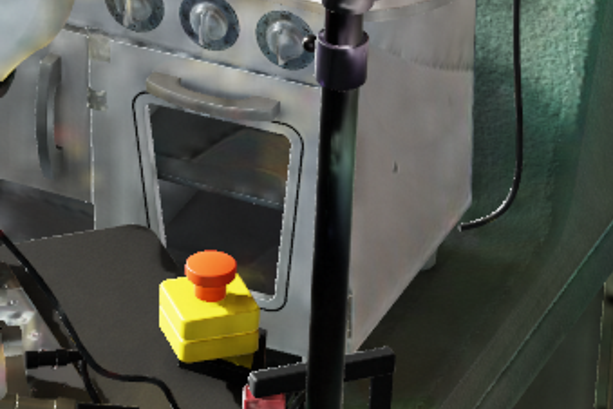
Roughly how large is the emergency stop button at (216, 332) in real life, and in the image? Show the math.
Physical size ≈ 10.9 cm
Endpoints: (186, 262), (239, 385)
Size in pixels = √((239 − 186)² + (385 − 262)²) = 134 px
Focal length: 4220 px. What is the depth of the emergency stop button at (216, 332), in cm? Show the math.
Depth = focal length × physical size / size in pixels = 4220 × 10.9 / 134 = 343.3 cm
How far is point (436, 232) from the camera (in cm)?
403.7
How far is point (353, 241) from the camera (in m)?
3.827
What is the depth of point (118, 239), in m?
3.545
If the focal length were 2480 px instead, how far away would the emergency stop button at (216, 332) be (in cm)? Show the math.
Depth = focal length × physical size / size in pixels = 2480 × 10.9 / 134 = 201.7 cm
